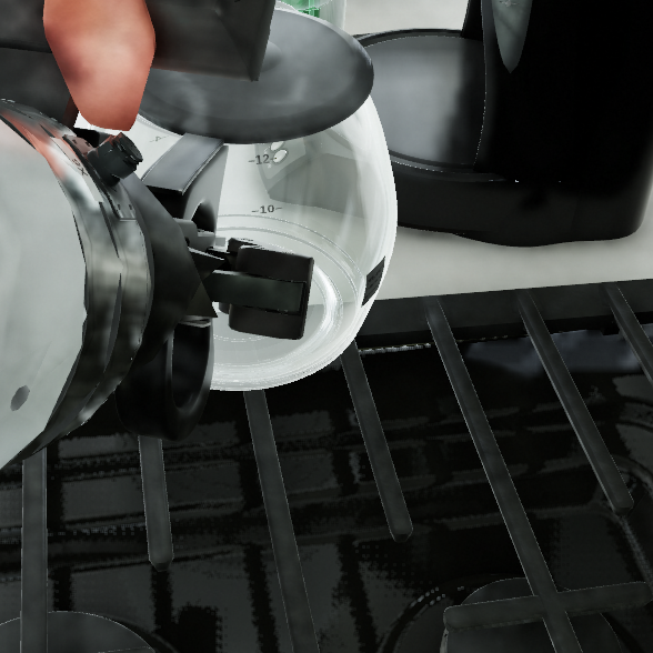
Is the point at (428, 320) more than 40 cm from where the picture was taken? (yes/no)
Yes

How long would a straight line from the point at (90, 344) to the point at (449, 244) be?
Around 47.5 cm

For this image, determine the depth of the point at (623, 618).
Around 53.1 cm

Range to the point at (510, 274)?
Around 67.4 cm

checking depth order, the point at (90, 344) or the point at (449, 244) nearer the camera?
The point at (90, 344)

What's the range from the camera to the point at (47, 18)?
Around 26.3 cm

